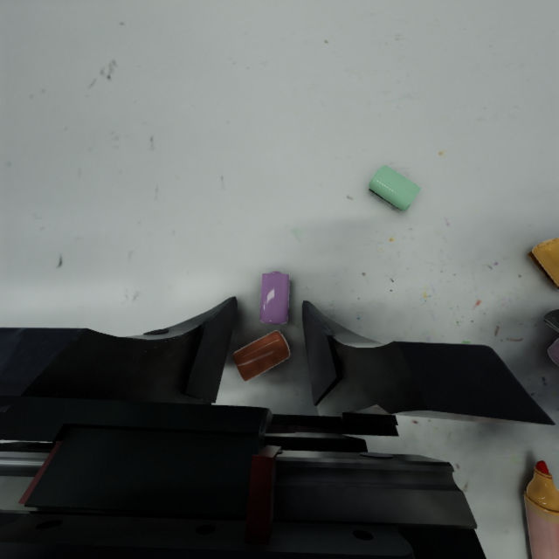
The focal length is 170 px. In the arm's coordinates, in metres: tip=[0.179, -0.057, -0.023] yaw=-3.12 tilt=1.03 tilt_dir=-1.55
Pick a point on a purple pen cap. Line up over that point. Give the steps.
Purple pen cap: at (272, 282)
Going straight down, the gripper lands at: (269, 295)
Error right in the picture: about 0.002 m
Error up in the picture: about 0.010 m
Picture right, in the arm's axes = (cos(yaw), sin(yaw)) = (cos(-3.12), sin(-3.12)) = (-1.000, -0.022)
Picture up, in the arm's axes = (-sin(yaw), cos(yaw)) = (0.022, -1.000)
Move = error right * picture right + error up * picture up = 0.002 * (-1.000, -0.022) + 0.010 * (0.022, -1.000) = (-0.002, -0.010) m
Target = tip + move = (0.179, -0.057) + (-0.002, -0.010) = (0.177, -0.067) m
Length of the move = sqrt((-0.002)^2 + (-0.010)^2) = 0.010 m
Lined up before the move (within 0.02 m)? 0.010 < 0.02, so yes
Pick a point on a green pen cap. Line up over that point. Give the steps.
Green pen cap: at (397, 192)
Going straight down, the gripper lands at: (269, 295)
Error right in the picture: about 0.110 m
Error up in the picture: about 0.094 m
Picture right, in the arm's axes = (cos(yaw), sin(yaw)) = (cos(-3.12), sin(-3.12)) = (-1.000, -0.022)
Picture up, in the arm's axes = (-sin(yaw), cos(yaw)) = (0.022, -1.000)
Move = error right * picture right + error up * picture up = 0.110 * (-1.000, -0.022) + 0.094 * (0.022, -1.000) = (-0.108, -0.096) m
Target = tip + move = (0.179, -0.057) + (-0.108, -0.096) = (0.071, -0.153) m
Length of the move = sqrt((-0.108)^2 + (-0.096)^2) = 0.144 m
Lined up before the move (within 0.02 m)? 0.144 >= 0.02, so no
